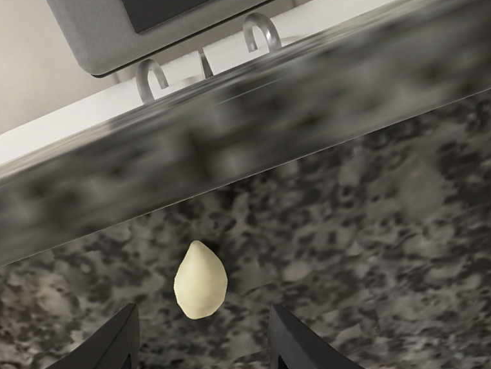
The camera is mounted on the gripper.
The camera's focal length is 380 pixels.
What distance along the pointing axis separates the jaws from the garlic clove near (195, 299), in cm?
1.4 centimeters.
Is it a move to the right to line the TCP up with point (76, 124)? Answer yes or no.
No.
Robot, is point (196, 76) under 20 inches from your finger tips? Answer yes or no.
Yes.
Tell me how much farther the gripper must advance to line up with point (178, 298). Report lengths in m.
0.018 meters.
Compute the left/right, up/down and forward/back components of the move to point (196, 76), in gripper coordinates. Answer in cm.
Left 0.5 centimeters, then up 4.4 centimeters, then forward 26.1 centimeters.
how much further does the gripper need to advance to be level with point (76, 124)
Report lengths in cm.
28.2 centimeters.
